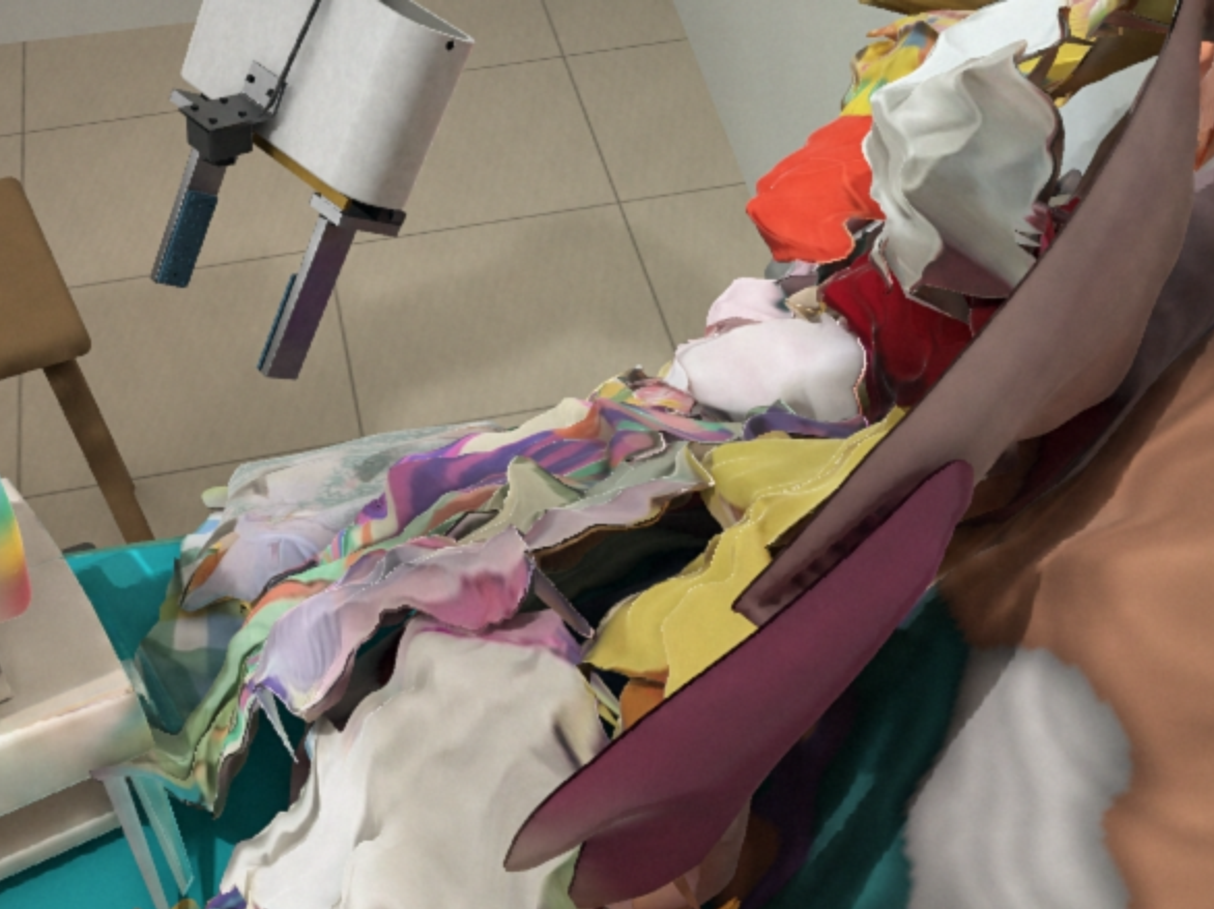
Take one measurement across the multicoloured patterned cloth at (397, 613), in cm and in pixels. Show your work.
Real span ≈ 34.2 cm
Edge pixels: (112, 802), (692, 418)
Apparent span = sqrt((692 - 112)^2 + (802 - 418)^2) = 696 px
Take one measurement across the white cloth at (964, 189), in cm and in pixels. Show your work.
Real span ≈ 14.6 cm
Edge pixels: (946, 314), (991, 6)
Apparent span = sqrt((991 - 946)^2 + (314 - 6)^2) = 311 px
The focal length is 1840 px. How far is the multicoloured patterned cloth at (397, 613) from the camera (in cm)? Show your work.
Distance from the camera = focal length * real span / apparent span = 1840 * 34.2 / 696 = 90.4 cm
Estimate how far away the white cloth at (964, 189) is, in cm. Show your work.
Distance from the camera = focal length * real span / apparent span = 1840 * 14.6 / 311 = 86.4 cm
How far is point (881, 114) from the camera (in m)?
0.85
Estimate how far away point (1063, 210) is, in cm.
77.9
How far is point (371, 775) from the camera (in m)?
0.77
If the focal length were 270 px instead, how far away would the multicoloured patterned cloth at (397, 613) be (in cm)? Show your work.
Distance from the camera = focal length * real span / apparent span = 270 * 34.2 / 696 = 13.3 cm
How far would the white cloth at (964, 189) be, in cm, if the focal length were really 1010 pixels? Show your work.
Distance from the camera = focal length * real span / apparent span = 1010 * 14.6 / 311 = 47.4 cm
